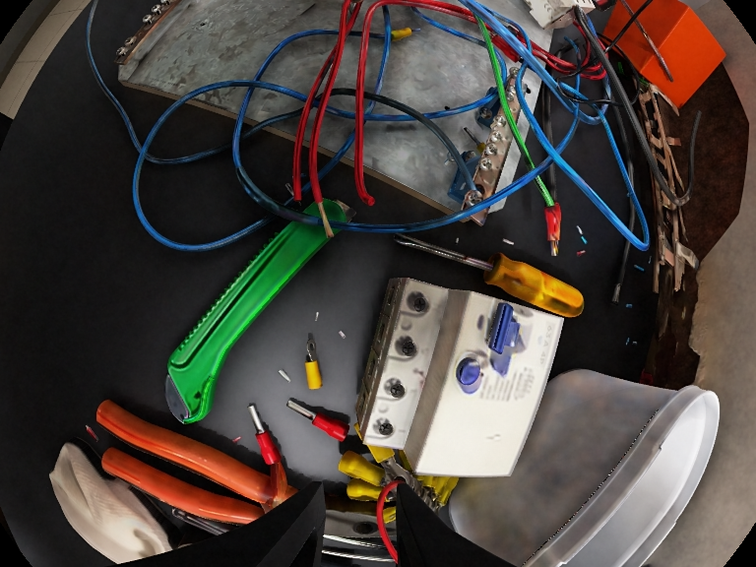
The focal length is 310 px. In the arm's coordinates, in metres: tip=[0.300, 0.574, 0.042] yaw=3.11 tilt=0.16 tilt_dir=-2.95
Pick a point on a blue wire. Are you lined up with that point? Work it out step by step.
Blue wire: pixel (531, 118)
Spot straight below the gripper: (343, 393)
Gap right in the picture: about 0.083 m
Gap up in the picture: about 0.140 m
Picture right, in the arm's axes = (cos(yaw), sin(yaw)) = (cos(3.11), sin(3.11)) = (-1.000, 0.032)
Picture up, in the arm's axes = (-sin(yaw), cos(yaw)) = (-0.032, -1.000)
Move = gap right * picture right + gap up * picture up = 0.083 * (-1.000, 0.032) + 0.140 * (-0.032, -1.000) = (-0.087, -0.137) m
Target = tip + move = (0.300, 0.574) + (-0.087, -0.137) = (0.213, 0.437) m
Distance to move = sqrt((-0.087)^2 + (-0.137)^2) = 0.162 m
Lined up (within 0.02 m)? 0.162 >= 0.02, so no
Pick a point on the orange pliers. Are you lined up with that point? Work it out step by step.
Orange pliers: pixel (174, 447)
Spot straight below the gripper: (343, 393)
Gap right in the picture: about -0.102 m
Gap up in the picture: about -0.031 m
Picture right, in the arm's axes = (cos(yaw), sin(yaw)) = (cos(3.11), sin(3.11)) = (-1.000, 0.032)
Picture up, in the arm's axes = (-sin(yaw), cos(yaw)) = (-0.032, -1.000)
Move = gap right * picture right + gap up * picture up = -0.102 * (-1.000, 0.032) + (-0.031) * (-0.032, -1.000) = (0.103, 0.028) m
Target = tip + move = (0.300, 0.574) + (0.103, 0.028) = (0.403, 0.602) m
Distance to move = sqrt(0.103^2 + 0.028^2) = 0.107 m
Lined up (within 0.02 m)? 0.107 >= 0.02, so no
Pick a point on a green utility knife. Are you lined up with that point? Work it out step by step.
Green utility knife: pixel (204, 360)
Spot straight below the gripper: (343, 393)
Gap right in the picture: about -0.076 m
Gap up in the picture: about 0.023 m
Picture right, in the arm's axes = (cos(yaw), sin(yaw)) = (cos(3.11), sin(3.11)) = (-1.000, 0.032)
Picture up, in the arm's axes = (-sin(yaw), cos(yaw)) = (-0.032, -1.000)
Move = gap right * picture right + gap up * picture up = -0.076 * (-1.000, 0.032) + 0.023 * (-0.032, -1.000) = (0.075, -0.025) m
Target = tip + move = (0.300, 0.574) + (0.075, -0.025) = (0.375, 0.549) m
Distance to move = sqrt(0.075^2 + (-0.025)^2) = 0.079 m
Lined up (within 0.02 m)? 0.079 >= 0.02, so no
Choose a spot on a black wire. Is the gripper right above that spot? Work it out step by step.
Black wire: pixel (623, 136)
Spot straight below the gripper: (343, 393)
Gap right in the picture: about 0.243 m
Gap up in the picture: about 0.195 m
Picture right, in the arm's axes = (cos(yaw), sin(yaw)) = (cos(3.11), sin(3.11)) = (-1.000, 0.032)
Picture up, in the arm's axes = (-sin(yaw), cos(yaw)) = (-0.032, -1.000)
Move = gap right * picture right + gap up * picture up = 0.243 * (-1.000, 0.032) + 0.195 * (-0.032, -1.000) = (-0.249, -0.187) m
Target = tip + move = (0.300, 0.574) + (-0.249, -0.187) = (0.051, 0.387) m
Distance to move = sqrt((-0.249)^2 + (-0.187)^2) = 0.311 m
Lined up (within 0.02 m)? 0.311 >= 0.02, so no
